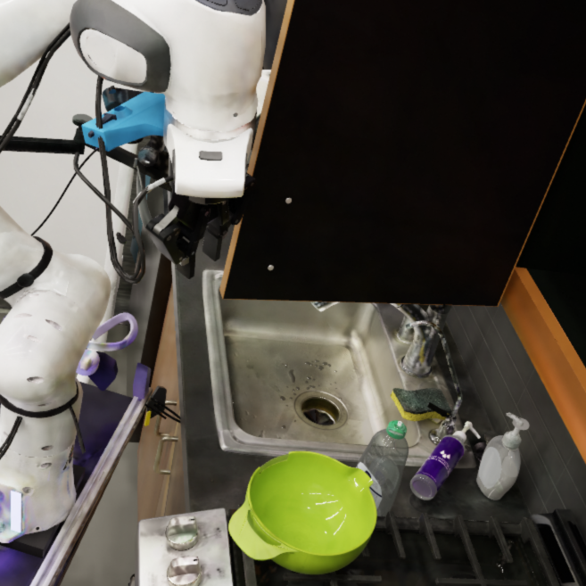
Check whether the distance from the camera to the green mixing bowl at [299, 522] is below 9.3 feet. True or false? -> True.
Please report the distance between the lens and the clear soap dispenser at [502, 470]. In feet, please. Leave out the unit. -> 5.5
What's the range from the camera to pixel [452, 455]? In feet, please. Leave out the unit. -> 5.6
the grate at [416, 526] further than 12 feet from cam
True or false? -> False.
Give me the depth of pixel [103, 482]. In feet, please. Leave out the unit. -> 4.9
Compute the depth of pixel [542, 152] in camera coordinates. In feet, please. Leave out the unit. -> 3.7
